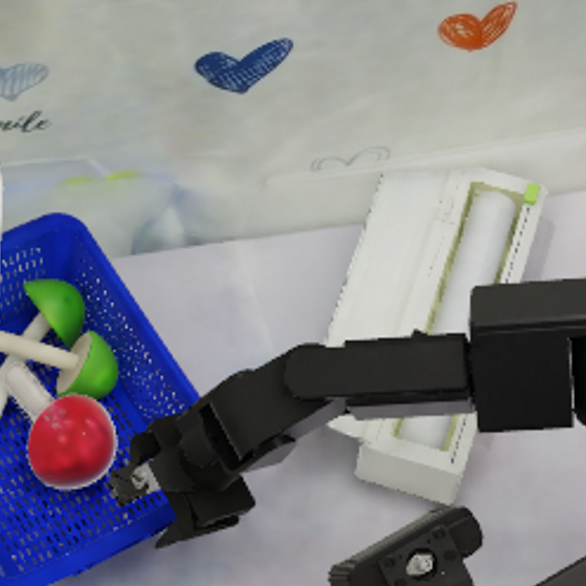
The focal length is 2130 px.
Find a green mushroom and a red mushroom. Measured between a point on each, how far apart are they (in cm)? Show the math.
Green mushroom: pixel (98, 360), depth ≈ 202.7 cm
Red mushroom: pixel (86, 428), depth ≈ 197.1 cm
Offset across the image ≈ 6.6 cm
Depth offset = 202.7 − 197.1 = 5.6 cm
Straight-line distance = √(offset across the image² + depth offset²) = √(6.6² + 5.6²) = 8.7 cm
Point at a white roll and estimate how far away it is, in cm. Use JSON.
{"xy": [466, 268], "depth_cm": 208.1}
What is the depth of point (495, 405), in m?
1.72
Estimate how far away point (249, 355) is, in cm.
211.0
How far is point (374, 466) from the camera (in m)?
2.00
